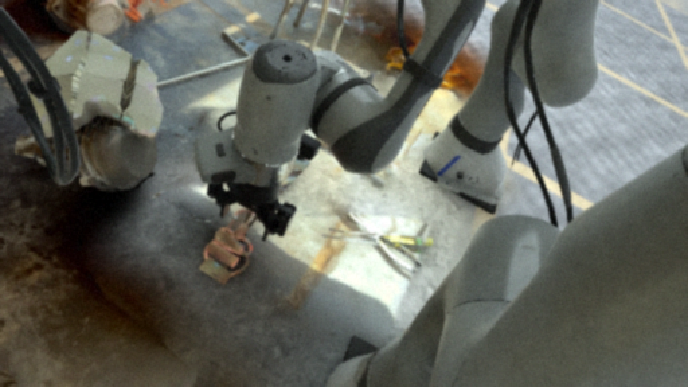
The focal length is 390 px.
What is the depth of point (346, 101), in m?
0.470
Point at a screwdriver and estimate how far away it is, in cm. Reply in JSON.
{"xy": [410, 238], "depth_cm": 78.1}
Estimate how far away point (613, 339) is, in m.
0.210
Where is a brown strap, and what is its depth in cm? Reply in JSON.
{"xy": [214, 265], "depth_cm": 63.5}
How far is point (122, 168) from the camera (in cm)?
58.2
